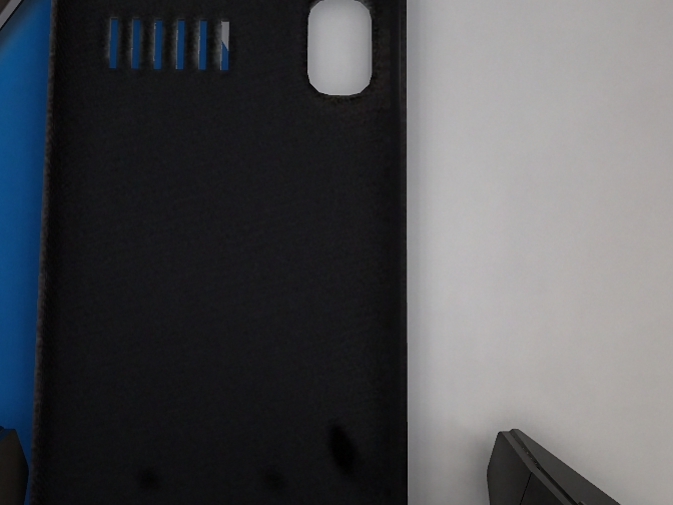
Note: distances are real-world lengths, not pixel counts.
Query: How much distance lies between the spot at pixel (210,415) and the spot at pixel (220,108), point to point?
Result: The Euclidean distance from the spot at pixel (210,415) to the spot at pixel (220,108) measures 4.6 centimeters.
Query: How far is the spot at pixel (84,175) from me, looking through this camera?
Result: The distance from the camera to the spot at pixel (84,175) is 15.8 centimeters.
Query: Along the viewing direction, how far away is the spot at pixel (82,310)?
Result: The camera is separated from the spot at pixel (82,310) by 15.5 centimeters.
